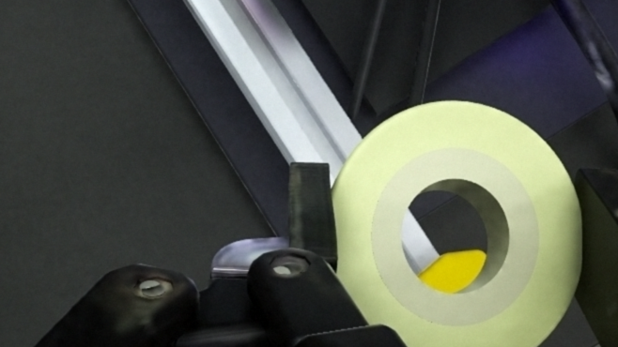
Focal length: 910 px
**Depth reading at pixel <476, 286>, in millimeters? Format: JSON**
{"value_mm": 166}

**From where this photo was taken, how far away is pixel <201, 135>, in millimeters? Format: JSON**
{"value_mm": 366}

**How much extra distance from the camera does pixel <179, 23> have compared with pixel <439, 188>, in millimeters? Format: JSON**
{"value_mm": 184}

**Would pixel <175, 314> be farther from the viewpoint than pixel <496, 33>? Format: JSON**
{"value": false}

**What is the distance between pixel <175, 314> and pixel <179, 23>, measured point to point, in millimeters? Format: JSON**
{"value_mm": 261}

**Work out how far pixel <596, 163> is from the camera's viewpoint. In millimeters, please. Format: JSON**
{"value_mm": 367}

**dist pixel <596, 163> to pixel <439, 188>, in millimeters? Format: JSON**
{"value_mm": 210}

